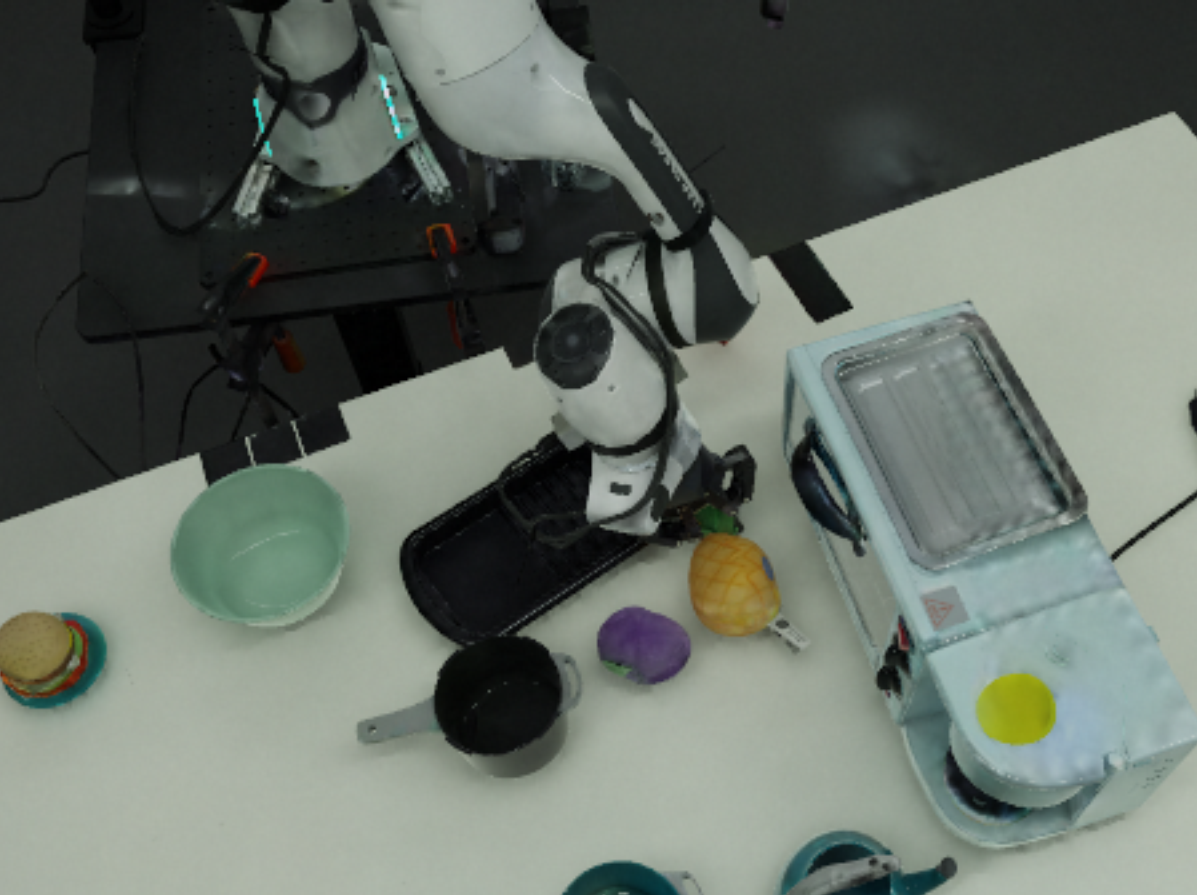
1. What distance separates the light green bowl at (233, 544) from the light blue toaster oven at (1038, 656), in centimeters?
78 centimetres
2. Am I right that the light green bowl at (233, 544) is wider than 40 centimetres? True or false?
false
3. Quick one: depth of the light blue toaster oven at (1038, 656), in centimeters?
104 centimetres
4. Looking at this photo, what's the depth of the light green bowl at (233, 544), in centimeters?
130 centimetres
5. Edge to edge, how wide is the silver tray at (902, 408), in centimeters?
16 centimetres
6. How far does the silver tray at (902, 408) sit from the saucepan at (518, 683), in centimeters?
44 centimetres
